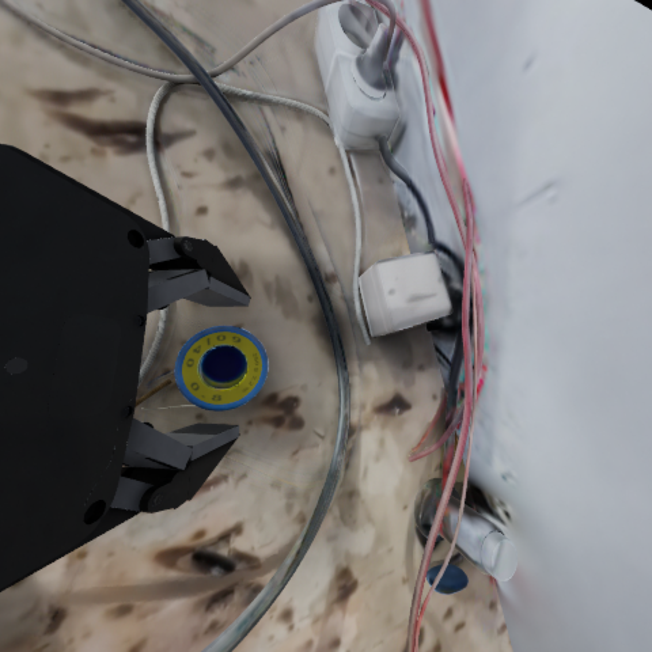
The estimated width of the white box is 0.069 m.
The white power socket sits 0.205 m from the camera.
